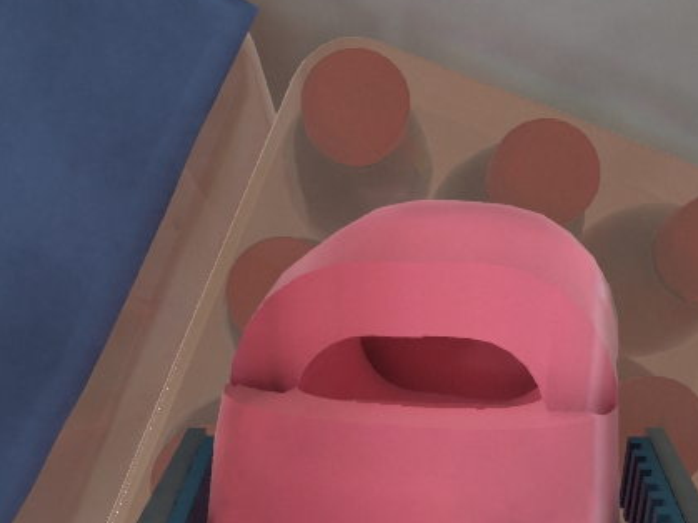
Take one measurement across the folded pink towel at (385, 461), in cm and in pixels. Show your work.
True size ~ 6.4 cm
Edge pixels: (213, 461), (617, 461)
Apparent size = 617 - 213 = 404 px
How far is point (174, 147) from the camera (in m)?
0.23
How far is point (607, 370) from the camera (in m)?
0.14
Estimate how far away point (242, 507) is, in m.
0.12
